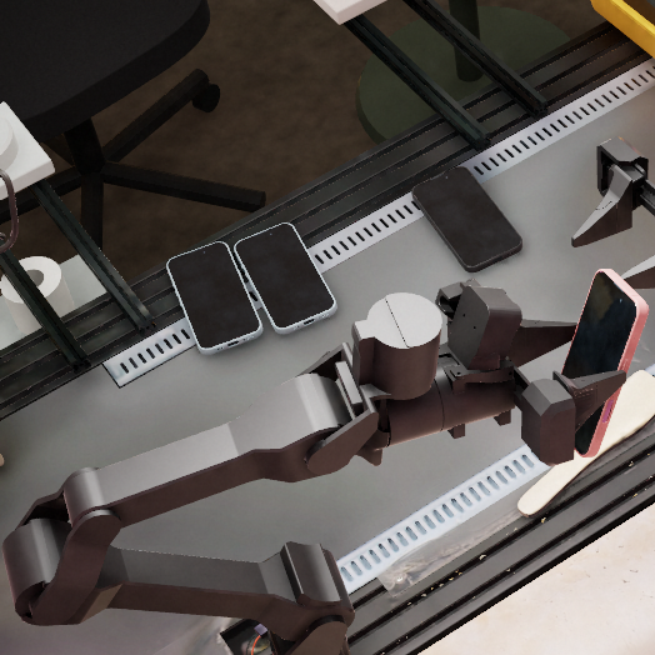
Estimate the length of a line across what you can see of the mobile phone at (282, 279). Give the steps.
True span ≈ 7.6 cm
Endpoints: (256, 293), (314, 262)
Span in pixels = √((314 − 256)² + (293 − 262)²) = 66 px
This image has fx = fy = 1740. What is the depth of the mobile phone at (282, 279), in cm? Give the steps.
Distance from the camera = focal length × true span ÷ span in pixels = 1740 × 7.6 ÷ 66 = 200.4 cm
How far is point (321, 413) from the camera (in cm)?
134.5
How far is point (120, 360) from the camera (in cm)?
191.6
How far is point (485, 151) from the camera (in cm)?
205.1
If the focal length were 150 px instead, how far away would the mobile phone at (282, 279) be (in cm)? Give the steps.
Distance from the camera = focal length × true span ÷ span in pixels = 150 × 7.6 ÷ 66 = 17.3 cm
